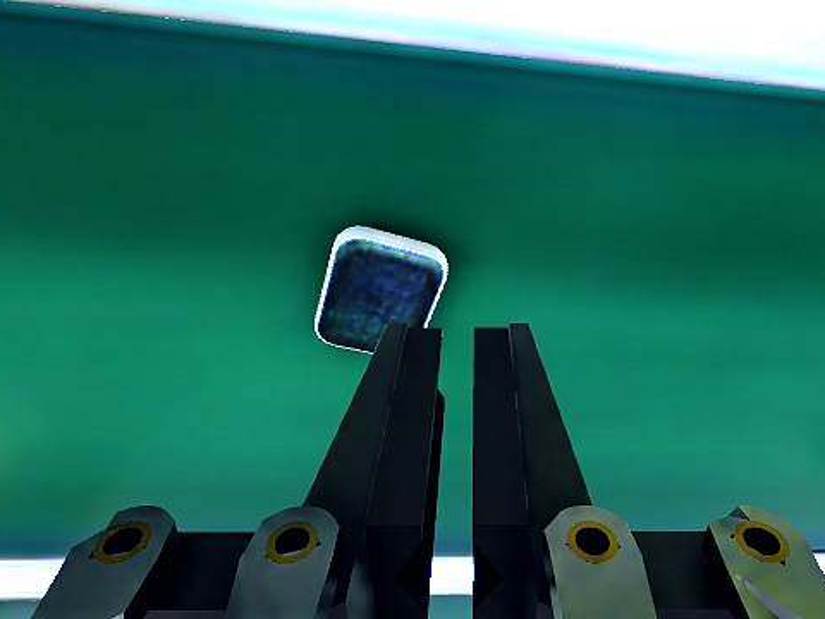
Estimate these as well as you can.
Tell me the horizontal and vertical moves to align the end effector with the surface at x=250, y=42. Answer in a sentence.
The lateral and vertical move bringing the gripper in line with the surface at x=250, y=42 is 5.5cm to the left and 6.5cm up.
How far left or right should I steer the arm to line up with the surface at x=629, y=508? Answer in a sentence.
The off-center distance of the surface at x=629, y=508 from the gripper centerline is 8.5cm to the right.
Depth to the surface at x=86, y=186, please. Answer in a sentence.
Measured from the camera, the surface at x=86, y=186 is 16.7cm away.
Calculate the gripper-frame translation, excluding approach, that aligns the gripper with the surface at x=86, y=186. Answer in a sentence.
To line the gripper up with the surface at x=86, y=186, it should move 11.1cm to the left and 2.6cm up.
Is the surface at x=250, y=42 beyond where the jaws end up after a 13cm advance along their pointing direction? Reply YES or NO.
NO.
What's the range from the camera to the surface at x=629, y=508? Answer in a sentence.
Judging by eye, the surface at x=629, y=508 is 29.9cm from the camera.
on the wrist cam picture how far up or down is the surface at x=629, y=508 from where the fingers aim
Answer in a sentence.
To line the gripper up with the surface at x=629, y=508 in its own frame, it must move 16.1cm down.
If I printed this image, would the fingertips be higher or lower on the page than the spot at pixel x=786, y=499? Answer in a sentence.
The fingertips are higher in the image.
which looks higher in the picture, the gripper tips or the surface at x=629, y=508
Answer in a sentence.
In the picture, the gripper tips appear higher than the surface at x=629, y=508.
